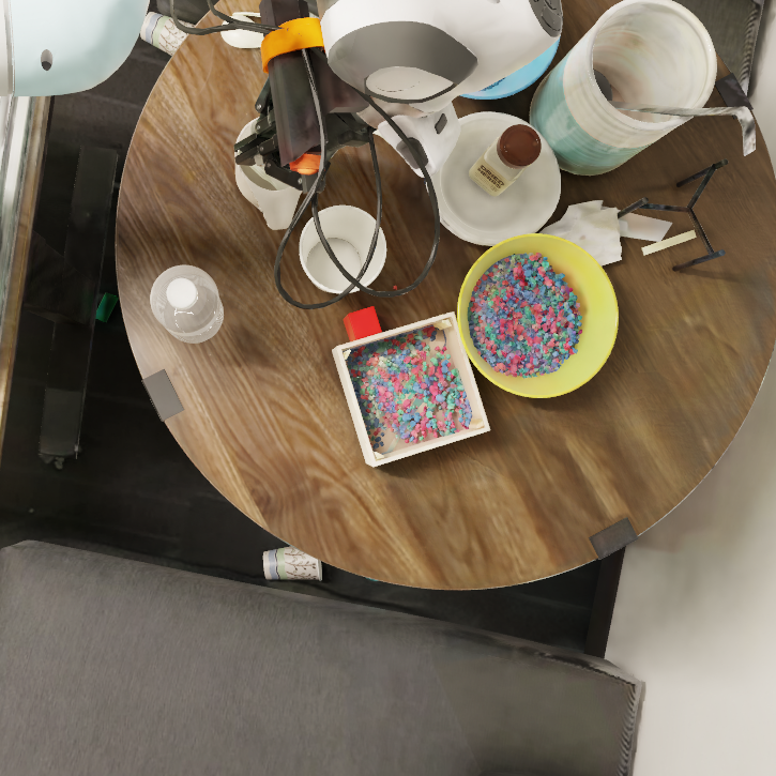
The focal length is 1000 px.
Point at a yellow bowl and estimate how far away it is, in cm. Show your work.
Pixel: (604, 317)
Edge pixels: (479, 257), (596, 374)
Size in pixels = sqrt((596 - 479)^2 + (374 - 257)^2) = 165 px
True size ≈ 17.6 cm
Distance from the camera = focal length * true size / size in pixels = 1000 * 17.6 / 165 = 106.7 cm
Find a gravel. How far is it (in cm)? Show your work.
Pixel: (522, 310)
Edge pixels: (513, 253), (534, 376)
Size in pixels = sqrt((534 - 513)^2 + (376 - 253)^2) = 125 px
True size ≈ 13.7 cm
Distance from the camera = focal length * true size / size in pixels = 1000 * 13.7 / 125 = 109.6 cm
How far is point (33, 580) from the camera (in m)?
1.710
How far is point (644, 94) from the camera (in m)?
1.114
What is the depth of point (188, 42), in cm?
111.6
